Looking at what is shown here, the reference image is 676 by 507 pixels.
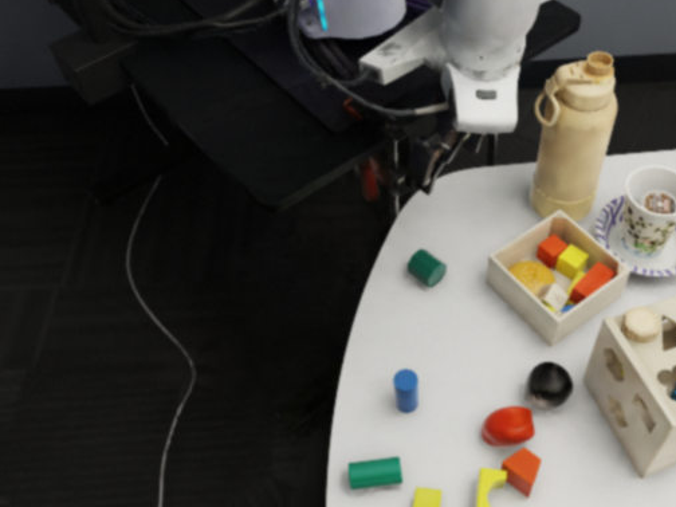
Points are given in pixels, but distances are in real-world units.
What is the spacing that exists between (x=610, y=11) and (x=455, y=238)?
1.354 metres

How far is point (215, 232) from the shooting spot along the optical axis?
80.40 inches

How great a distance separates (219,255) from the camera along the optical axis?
1991 millimetres

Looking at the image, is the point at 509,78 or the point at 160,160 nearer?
the point at 509,78

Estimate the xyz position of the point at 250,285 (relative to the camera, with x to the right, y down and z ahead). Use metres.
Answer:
(-0.223, 0.081, 1.921)

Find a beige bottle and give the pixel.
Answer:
(570, 148)

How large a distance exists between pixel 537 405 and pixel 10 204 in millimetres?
1783

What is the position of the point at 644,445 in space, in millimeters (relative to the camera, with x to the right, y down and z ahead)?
(336, 212, 781)

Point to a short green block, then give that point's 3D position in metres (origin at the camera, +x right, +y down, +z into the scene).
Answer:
(427, 262), at (0.121, 0.012, 0.993)

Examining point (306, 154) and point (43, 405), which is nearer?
point (306, 154)

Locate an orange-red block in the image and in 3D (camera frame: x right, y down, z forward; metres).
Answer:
(525, 470), at (0.207, 0.240, 0.800)

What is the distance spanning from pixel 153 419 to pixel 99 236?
59.9cm

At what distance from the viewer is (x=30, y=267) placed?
203.1cm

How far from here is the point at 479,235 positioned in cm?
106.2

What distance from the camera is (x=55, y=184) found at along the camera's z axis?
7.271 ft

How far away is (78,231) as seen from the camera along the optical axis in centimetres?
209.4

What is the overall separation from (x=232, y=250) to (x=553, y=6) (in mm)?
1119

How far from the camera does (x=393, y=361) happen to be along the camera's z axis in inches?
37.37

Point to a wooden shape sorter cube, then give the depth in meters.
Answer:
(664, 421), 0.720 meters

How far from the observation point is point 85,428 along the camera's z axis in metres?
1.719

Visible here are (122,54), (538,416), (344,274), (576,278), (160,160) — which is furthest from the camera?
(160,160)

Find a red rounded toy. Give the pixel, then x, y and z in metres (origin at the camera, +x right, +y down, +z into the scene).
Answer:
(509, 424), at (0.196, 0.196, 0.830)
